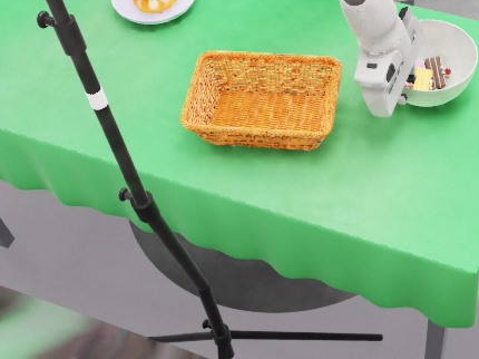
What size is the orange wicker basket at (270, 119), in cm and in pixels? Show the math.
Actual size ≈ 30.1 cm
Edges: (187, 95), (336, 104)
Size in the image = √((336 - 187)² + (104 - 95)²) = 149 px
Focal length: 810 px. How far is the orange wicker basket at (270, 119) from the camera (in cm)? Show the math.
Distance = focal length · actual size / size in the image = 810 · 30.1 / 149 = 163.6 cm
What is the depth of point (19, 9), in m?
1.919
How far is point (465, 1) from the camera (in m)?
2.903
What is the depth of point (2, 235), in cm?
240.6
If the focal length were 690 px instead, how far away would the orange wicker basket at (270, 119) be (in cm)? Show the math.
Distance = focal length · actual size / size in the image = 690 · 30.1 / 149 = 139.4 cm
